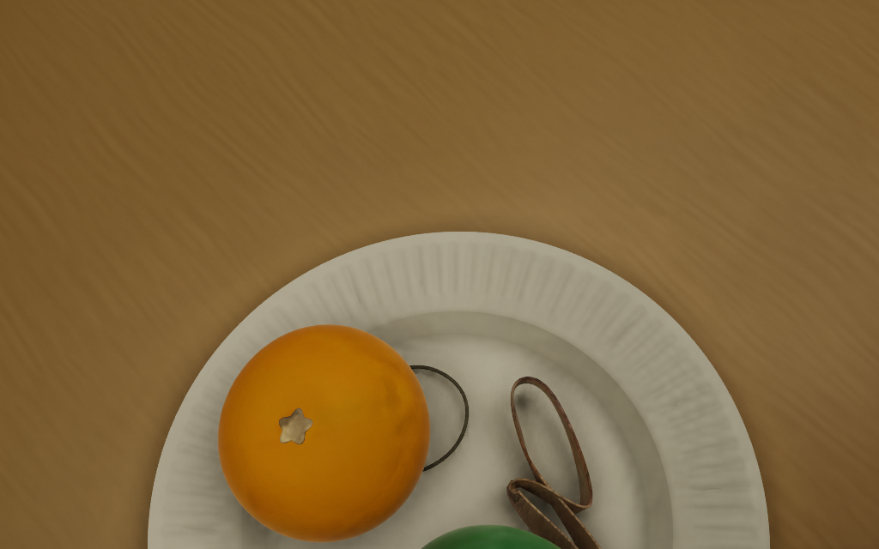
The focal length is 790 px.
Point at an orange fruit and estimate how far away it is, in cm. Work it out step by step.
Position in the image: (319, 468)
Endpoints: (264, 524), (385, 343)
Apparent size = sqrt((385 - 264)^2 + (524 - 343)^2) = 218 px
True size ≈ 7.3 cm
Depth = focal length * true size / apparent size = 790 * 7.3 / 218 = 26.5 cm
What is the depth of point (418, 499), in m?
0.309
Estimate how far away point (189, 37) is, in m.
0.389
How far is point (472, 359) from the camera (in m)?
0.329
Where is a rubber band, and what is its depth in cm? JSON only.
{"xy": [540, 490], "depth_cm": 29.8}
